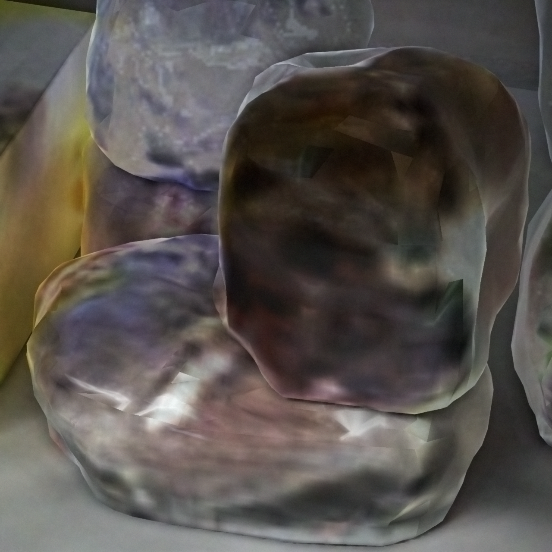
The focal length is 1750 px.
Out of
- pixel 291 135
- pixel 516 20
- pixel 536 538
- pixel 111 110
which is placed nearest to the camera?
pixel 291 135

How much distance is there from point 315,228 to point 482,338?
0.072 m

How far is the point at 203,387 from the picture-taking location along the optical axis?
1.582 ft

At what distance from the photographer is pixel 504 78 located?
0.709 meters

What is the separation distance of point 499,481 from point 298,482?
0.243ft

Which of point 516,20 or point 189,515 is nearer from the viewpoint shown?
point 189,515

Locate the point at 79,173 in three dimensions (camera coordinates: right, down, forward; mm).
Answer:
(-67, -35, 600)

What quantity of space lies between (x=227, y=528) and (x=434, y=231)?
11.8 cm

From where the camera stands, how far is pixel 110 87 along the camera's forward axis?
552 millimetres

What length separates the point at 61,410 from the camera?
49.3 centimetres

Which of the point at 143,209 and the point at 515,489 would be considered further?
the point at 143,209

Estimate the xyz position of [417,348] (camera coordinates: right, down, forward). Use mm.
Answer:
(37, 19, 455)

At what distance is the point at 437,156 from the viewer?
448 mm

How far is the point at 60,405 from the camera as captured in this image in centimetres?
49.4

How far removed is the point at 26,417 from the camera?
54.4 centimetres

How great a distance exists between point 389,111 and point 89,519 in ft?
0.504

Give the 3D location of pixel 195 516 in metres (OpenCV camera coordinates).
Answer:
(-0.023, 0.069, 0.504)

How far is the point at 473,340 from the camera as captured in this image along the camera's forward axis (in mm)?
477

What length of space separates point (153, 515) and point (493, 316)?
0.375ft

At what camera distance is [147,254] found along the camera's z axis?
523 mm

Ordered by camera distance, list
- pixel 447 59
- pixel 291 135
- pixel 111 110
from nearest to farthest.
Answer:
pixel 291 135 → pixel 447 59 → pixel 111 110

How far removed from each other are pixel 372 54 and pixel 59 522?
0.162m

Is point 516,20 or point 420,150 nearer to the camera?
point 420,150
